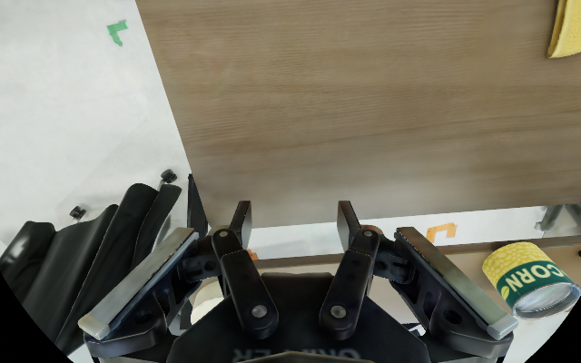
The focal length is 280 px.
Sideways and up-down adjustment to point the claw at the corn can at <526, 281>? [cm] Digits only. Count right and up as positive. -> [+24.0, -11.3]
How far forward of the tool tip is the corn can at <526, 281>, along the tool axis? [cm] Digits only. -> 5.2
closest to fingertips? point <438, 183> / point <258, 143> -> point <258, 143>
If the hand keeps moving straight where it points, how far until the fingertips are level with point <373, 149>? [cm] Digits only. -> 20.8
Does point <373, 149> lie left or right of the jaws? -> right
